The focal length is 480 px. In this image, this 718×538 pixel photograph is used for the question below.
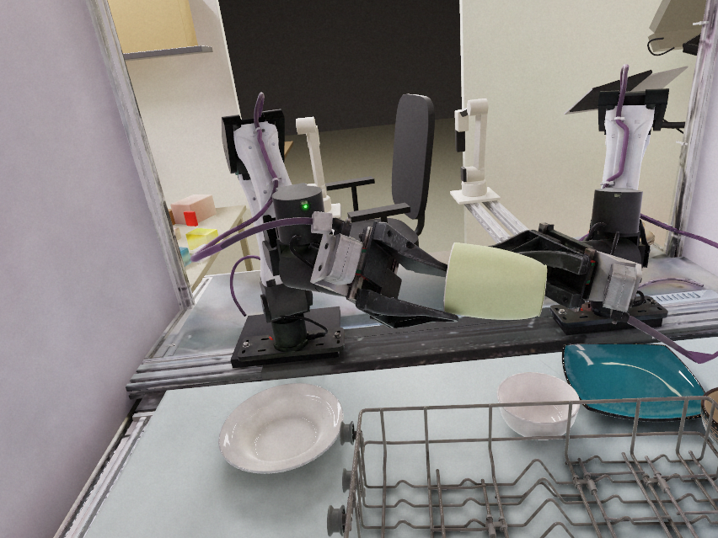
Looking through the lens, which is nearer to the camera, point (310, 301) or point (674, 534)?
point (674, 534)

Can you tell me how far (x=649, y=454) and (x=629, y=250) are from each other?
0.894ft

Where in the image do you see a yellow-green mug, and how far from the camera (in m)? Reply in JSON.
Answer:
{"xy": [468, 281], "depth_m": 0.504}

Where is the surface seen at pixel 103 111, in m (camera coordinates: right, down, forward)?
(-0.497, -0.307, 0.936)

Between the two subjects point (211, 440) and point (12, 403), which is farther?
point (211, 440)

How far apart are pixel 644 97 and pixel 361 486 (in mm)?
669

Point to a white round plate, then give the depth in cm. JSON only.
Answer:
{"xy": [273, 428], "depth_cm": 74.7}

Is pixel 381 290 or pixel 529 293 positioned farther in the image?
pixel 381 290

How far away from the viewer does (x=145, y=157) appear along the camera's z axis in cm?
102.2

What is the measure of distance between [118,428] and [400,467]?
1.720 feet

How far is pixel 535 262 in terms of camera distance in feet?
1.675

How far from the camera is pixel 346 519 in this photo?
485mm

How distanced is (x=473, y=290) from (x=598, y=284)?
0.167 meters

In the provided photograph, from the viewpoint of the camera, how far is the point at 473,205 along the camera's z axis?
155.8 centimetres

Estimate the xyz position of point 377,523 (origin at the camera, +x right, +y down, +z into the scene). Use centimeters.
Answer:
(2.2, 30.8, 58.5)

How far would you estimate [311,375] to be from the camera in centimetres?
89.7

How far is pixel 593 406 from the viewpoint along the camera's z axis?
69.4 centimetres

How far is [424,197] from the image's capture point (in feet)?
6.979

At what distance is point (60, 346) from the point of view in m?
0.731
